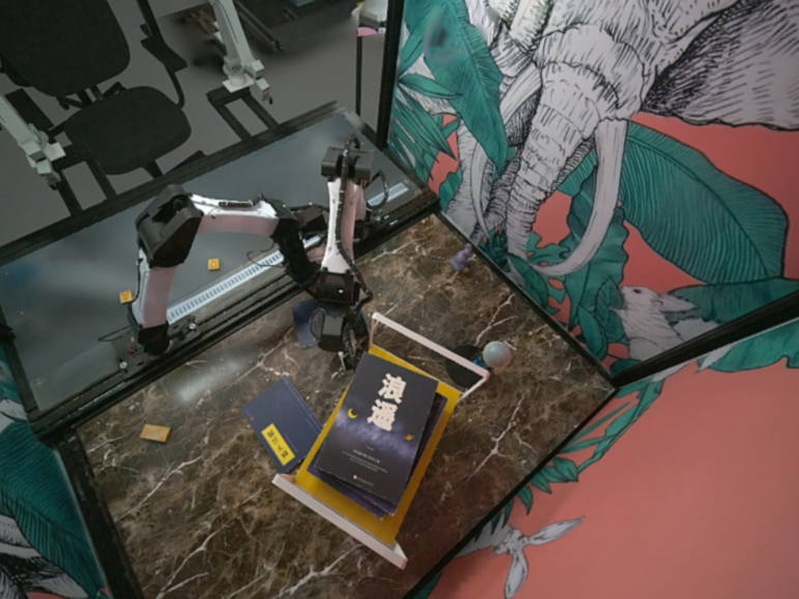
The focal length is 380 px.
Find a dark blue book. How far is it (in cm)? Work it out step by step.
Position in the image: (277, 408)
Edges: (261, 441), (308, 407)
Size in the image = √((308 − 261)² + (441 − 407)²) = 58 px
Physical size ≈ 12.9 cm
Depth = focal length × physical size / size in the image = 380 × 12.9 / 58 = 84.5 cm
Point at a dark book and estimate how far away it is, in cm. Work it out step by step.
Position in the image: (365, 444)
Edges: (356, 485), (407, 368)
Size in the image = √((407 − 356)² + (485 − 368)²) = 128 px
Physical size ≈ 20.9 cm
Depth = focal length × physical size / size in the image = 380 × 20.9 / 128 = 62.0 cm
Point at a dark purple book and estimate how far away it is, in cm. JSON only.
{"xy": [440, 399], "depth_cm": 67.1}
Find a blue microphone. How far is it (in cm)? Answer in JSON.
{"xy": [500, 353], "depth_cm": 71.4}
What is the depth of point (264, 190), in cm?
121.4
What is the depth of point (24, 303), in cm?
100.5
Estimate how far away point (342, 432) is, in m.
0.628
